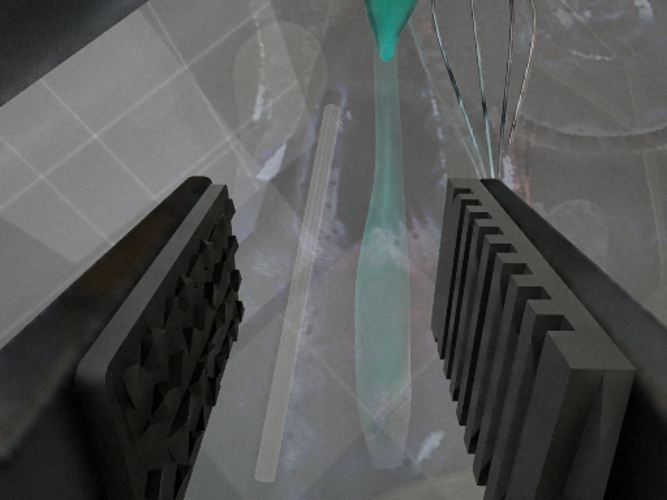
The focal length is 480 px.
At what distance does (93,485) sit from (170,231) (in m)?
0.024

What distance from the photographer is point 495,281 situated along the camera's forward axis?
0.044 meters

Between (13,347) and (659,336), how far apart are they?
44mm

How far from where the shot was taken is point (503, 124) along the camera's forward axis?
196 millimetres

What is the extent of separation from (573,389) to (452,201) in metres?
0.034

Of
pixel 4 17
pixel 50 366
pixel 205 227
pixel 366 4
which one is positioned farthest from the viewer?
pixel 366 4

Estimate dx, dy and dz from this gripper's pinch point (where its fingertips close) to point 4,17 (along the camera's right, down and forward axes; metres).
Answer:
(-0.123, -0.087, 0.108)

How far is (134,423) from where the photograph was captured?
3.5 centimetres

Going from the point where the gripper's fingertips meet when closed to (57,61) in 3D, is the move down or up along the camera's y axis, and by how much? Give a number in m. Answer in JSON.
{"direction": "up", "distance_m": 0.081}

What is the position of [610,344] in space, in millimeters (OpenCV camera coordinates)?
(19, 6, 32)

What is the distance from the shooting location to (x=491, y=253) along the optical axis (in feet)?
0.153

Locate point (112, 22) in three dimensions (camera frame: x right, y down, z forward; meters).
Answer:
(-0.096, -0.099, 0.209)

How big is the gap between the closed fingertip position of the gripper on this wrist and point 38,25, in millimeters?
189

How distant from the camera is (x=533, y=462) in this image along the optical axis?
36 mm

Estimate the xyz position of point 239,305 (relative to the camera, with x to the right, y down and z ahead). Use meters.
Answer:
(-0.014, 0.008, 0.070)

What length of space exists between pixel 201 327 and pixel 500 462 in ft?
0.104

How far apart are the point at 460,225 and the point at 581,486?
3.2 centimetres

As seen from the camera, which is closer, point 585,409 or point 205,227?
point 585,409

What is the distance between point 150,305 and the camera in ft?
0.126

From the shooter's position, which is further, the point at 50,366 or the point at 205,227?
the point at 205,227

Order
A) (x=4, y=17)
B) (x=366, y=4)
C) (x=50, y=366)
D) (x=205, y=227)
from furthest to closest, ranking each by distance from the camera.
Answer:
(x=366, y=4), (x=4, y=17), (x=205, y=227), (x=50, y=366)

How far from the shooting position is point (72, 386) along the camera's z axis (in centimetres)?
3.1

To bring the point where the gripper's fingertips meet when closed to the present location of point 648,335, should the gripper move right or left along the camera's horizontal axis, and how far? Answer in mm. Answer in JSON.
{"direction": "right", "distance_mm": 20}

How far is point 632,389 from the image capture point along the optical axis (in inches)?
1.18

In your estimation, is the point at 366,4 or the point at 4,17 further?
the point at 366,4

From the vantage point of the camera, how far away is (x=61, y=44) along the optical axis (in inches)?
7.91
